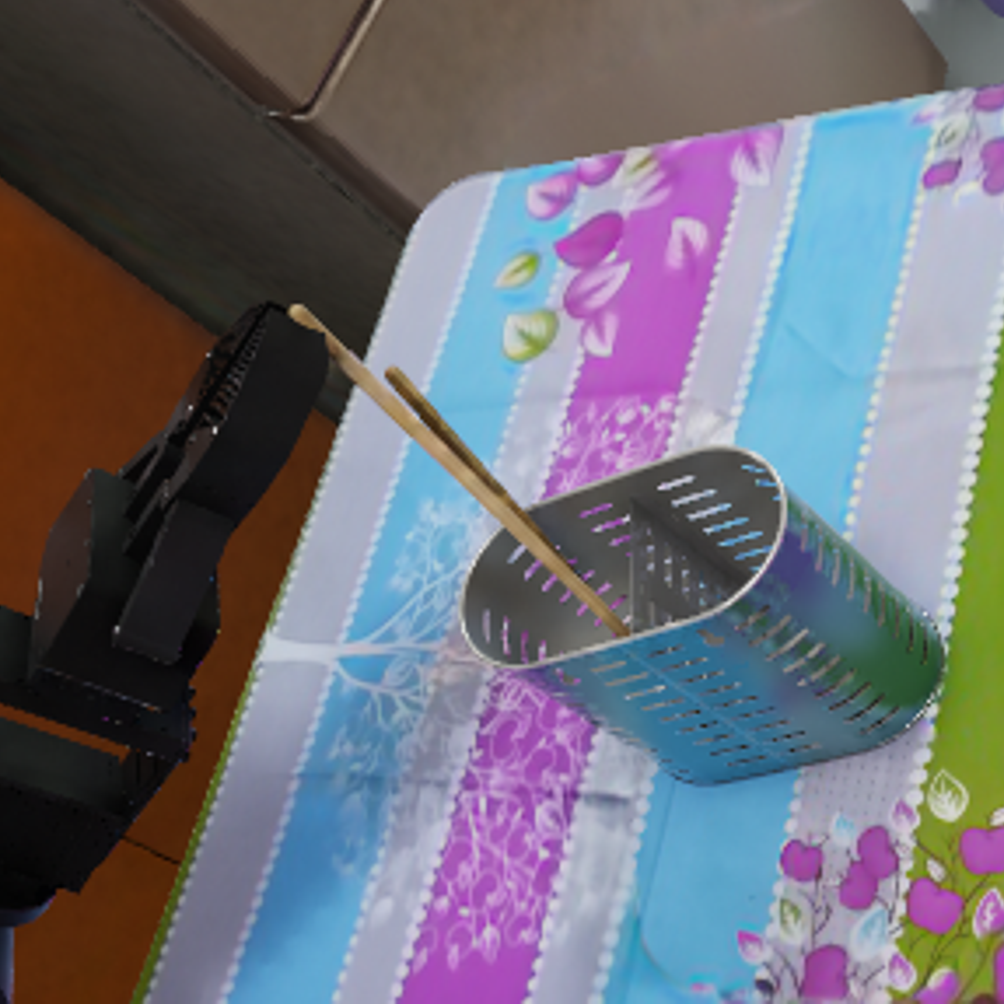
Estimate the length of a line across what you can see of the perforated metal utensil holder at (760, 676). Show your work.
True span ≈ 16.2 cm
Edge pixels: (556, 496), (835, 762)
Apparent span = √((835 − 556)² + (762 − 496)²) = 385 px
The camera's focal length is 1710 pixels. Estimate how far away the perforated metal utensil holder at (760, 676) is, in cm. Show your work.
Depth = focal length × true span / apparent span = 1710 × 16.2 / 385 = 72.0 cm
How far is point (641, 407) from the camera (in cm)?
89.5
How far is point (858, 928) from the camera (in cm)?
67.3
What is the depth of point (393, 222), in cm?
134.9
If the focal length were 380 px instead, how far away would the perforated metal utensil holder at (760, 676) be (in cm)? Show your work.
Depth = focal length × true span / apparent span = 380 × 16.2 / 385 = 16.0 cm
